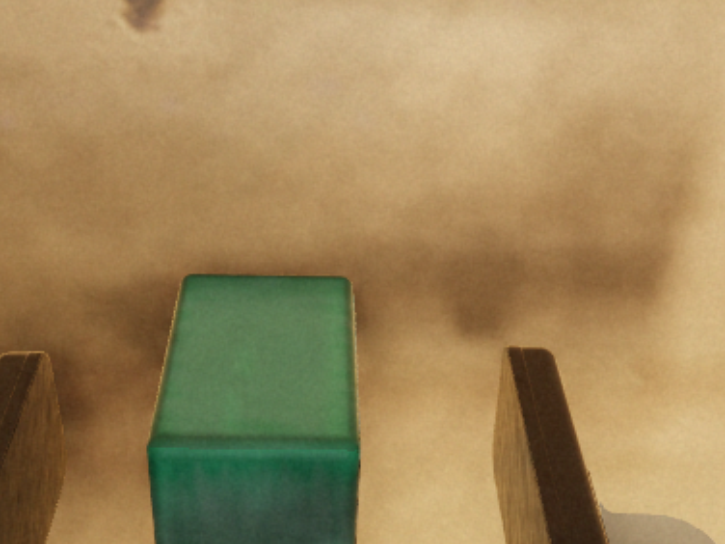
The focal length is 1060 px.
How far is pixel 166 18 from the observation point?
0.137 meters

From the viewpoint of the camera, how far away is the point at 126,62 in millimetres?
140

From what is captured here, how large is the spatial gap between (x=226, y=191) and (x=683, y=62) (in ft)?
0.213

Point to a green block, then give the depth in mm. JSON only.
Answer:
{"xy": [240, 435], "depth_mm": 127}

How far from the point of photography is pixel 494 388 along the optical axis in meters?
0.172

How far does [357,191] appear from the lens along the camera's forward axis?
151mm

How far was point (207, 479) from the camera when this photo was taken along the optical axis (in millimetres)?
128

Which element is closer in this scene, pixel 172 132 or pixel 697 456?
pixel 172 132

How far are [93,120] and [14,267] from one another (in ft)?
0.091

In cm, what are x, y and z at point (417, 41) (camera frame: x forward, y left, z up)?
(14.0, -0.7, 3.0)

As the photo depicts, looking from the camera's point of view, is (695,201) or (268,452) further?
(695,201)

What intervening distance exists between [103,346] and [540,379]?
0.071m

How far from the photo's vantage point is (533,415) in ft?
0.411

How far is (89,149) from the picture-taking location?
146 millimetres

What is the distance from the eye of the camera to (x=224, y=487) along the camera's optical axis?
12.8cm

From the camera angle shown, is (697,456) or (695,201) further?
(697,456)

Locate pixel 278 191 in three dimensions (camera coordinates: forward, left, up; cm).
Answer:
(15.1, 1.2, 1.1)

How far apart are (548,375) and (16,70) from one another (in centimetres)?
8.0
